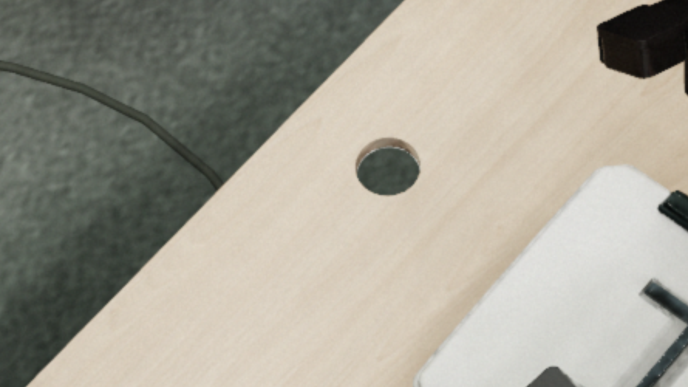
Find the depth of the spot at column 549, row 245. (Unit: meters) about 2.32 m
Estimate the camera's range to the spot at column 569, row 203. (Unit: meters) about 2.33 m
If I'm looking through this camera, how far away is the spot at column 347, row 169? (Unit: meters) about 2.51 m
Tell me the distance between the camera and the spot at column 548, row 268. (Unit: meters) about 2.31 m
